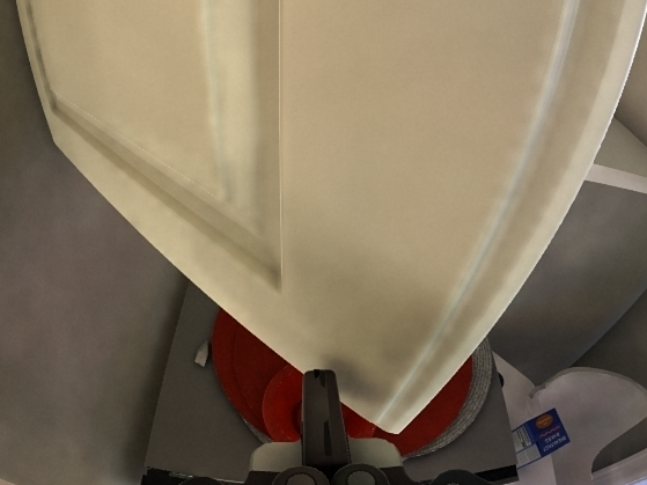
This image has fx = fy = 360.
Depth ordering question: the blue food box seen at (542, 434) in front of the spot at (270, 105) relative to the camera?
Answer: No
Depth ordering question: the spot at (607, 188) in front of the red place mat seen at (222, 336) relative to the camera?
Answer: No
Depth ordering question: the spot at (386, 366) in front of the grey round placemat seen at (480, 387) relative to the camera?
Answer: Yes
Depth ordering question: the spot at (15, 83) in front of the spot at (522, 354) relative to the camera?
Answer: Yes
Find the distance between the spot at (109, 83) and the camera. Report lengths in millimetres.
Answer: 106
